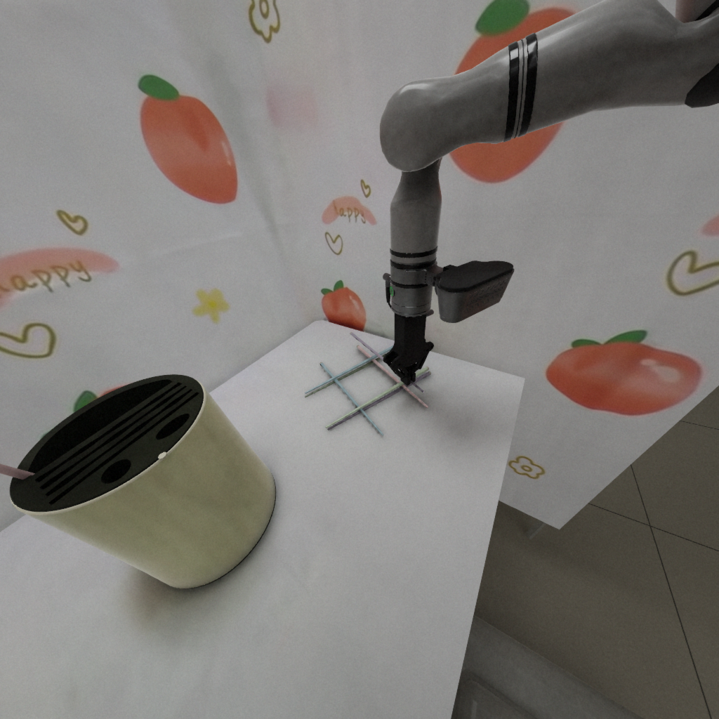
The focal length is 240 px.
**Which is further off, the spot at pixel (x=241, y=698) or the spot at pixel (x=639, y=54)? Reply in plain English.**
Of the spot at pixel (x=241, y=698) and the spot at pixel (x=639, y=54), the one sitting further away is the spot at pixel (x=241, y=698).

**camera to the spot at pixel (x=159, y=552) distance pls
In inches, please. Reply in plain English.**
The spot at pixel (x=159, y=552) lies at roughly 8.9 in from the camera.

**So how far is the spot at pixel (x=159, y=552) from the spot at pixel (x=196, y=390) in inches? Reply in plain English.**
The spot at pixel (x=159, y=552) and the spot at pixel (x=196, y=390) sit about 5.9 in from each other.

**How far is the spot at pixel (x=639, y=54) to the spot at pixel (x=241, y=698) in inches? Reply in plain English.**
The spot at pixel (x=241, y=698) lies at a distance from the spot at pixel (x=639, y=54) of about 22.9 in.

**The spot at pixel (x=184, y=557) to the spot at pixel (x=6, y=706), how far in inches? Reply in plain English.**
In the real scene, the spot at pixel (x=184, y=557) and the spot at pixel (x=6, y=706) are separated by 7.9 in, point to point.

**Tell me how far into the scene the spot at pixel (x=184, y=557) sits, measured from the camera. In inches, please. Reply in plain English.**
The camera is separated from the spot at pixel (x=184, y=557) by 9.6 in.

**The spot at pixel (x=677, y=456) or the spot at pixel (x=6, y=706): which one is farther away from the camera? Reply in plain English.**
Ranking the spot at pixel (x=677, y=456) and the spot at pixel (x=6, y=706) by depth, the farther comes out as the spot at pixel (x=677, y=456).

